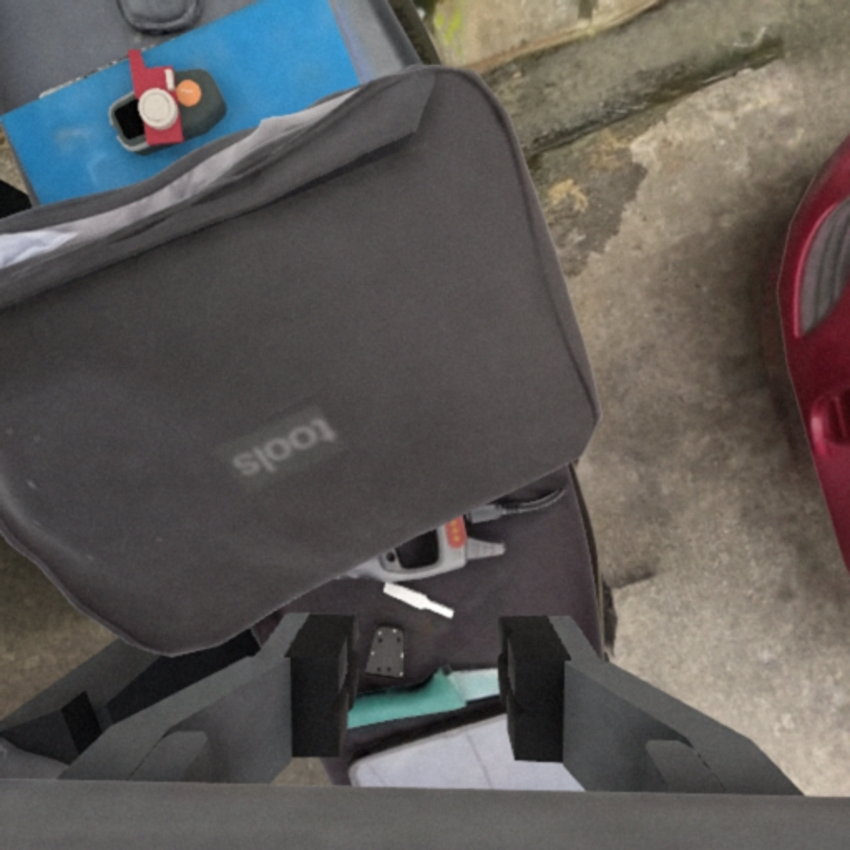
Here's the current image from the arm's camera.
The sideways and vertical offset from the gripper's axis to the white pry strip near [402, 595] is 2.1 centimeters to the left and 8.0 centimeters down.
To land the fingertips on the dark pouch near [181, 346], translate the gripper 7.3 centimeters to the left, 7.0 centimeters up and 3.1 centimeters forward.
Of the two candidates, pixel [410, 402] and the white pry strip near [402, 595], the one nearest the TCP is pixel [410, 402].
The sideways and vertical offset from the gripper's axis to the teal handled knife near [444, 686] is 0.8 centimeters to the right and 13.8 centimeters down.
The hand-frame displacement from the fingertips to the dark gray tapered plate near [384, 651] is 3.4 centimeters to the left, 12.0 centimeters down and 18.6 centimeters forward.
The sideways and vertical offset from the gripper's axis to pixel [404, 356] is 0.9 centimeters to the left and 6.9 centimeters up.
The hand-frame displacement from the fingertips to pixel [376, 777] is 3.9 centimeters to the left, 20.6 centimeters down and 17.9 centimeters forward.
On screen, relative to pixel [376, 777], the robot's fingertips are higher.
